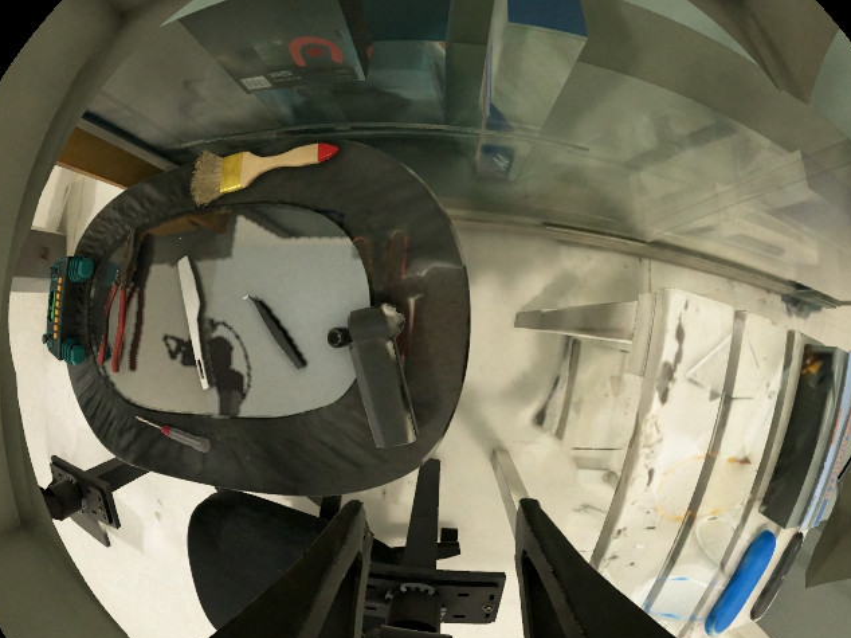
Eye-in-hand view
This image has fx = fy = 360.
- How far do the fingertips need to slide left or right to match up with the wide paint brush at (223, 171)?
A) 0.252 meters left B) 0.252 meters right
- A)
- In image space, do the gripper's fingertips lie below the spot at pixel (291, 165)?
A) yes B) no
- A)
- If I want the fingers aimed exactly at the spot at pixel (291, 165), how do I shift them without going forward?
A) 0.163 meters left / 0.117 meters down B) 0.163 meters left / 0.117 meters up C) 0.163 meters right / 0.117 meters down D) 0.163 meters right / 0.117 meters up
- B)
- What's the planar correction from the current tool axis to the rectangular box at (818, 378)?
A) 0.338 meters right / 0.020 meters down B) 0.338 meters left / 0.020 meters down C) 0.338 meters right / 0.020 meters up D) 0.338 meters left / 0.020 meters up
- A)
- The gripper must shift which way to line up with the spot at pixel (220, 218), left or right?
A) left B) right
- A)
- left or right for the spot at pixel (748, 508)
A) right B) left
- A)
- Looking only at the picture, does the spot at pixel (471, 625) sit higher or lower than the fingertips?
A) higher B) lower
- B)
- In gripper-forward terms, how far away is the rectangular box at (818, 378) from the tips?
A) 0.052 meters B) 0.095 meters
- B)
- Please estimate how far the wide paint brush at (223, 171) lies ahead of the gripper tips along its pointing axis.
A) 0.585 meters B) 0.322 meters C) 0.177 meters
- B)
